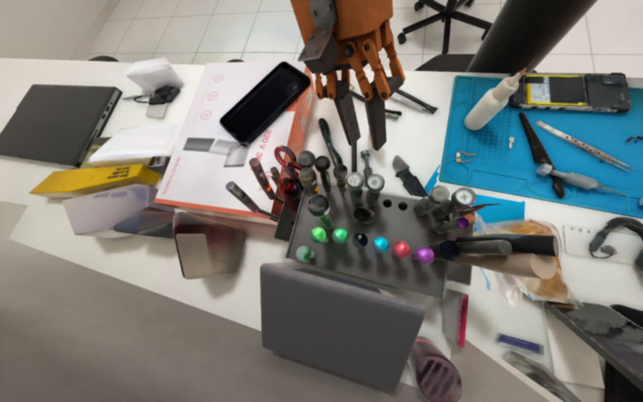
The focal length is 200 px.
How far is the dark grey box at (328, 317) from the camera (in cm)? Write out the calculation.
True size ≈ 16.0 cm
Edge pixels: (260, 294), (413, 346)
Size in the image = √((413 − 260)² + (346 − 294)²) = 162 px
Distance = focal length × true size / size in the image = 200 × 16.0 / 162 = 19.8 cm
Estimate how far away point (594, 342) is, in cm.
21.3
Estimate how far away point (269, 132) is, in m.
0.352
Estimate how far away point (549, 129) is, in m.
0.341
